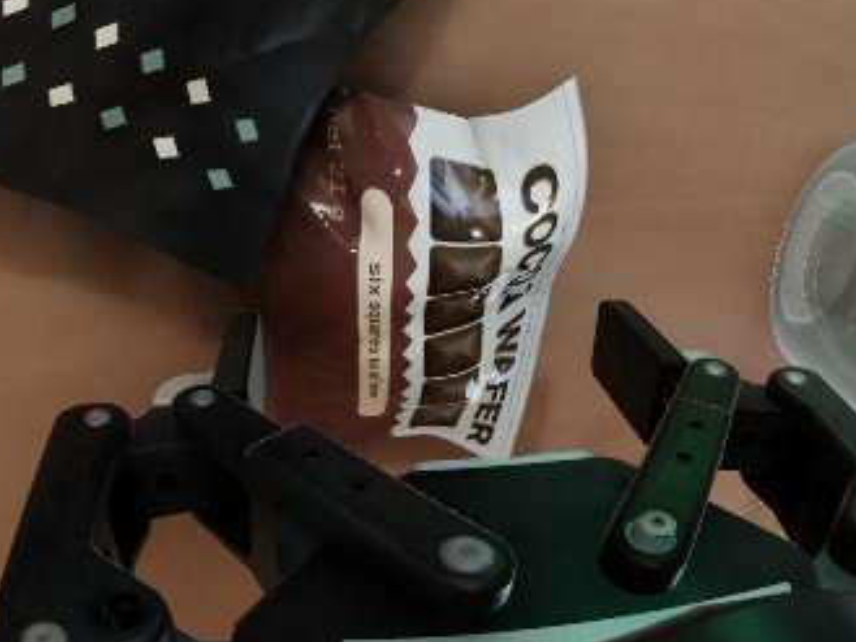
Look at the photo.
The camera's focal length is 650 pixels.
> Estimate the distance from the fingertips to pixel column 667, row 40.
4.5 inches from the fingertips.
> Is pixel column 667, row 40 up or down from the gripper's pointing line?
It's up.
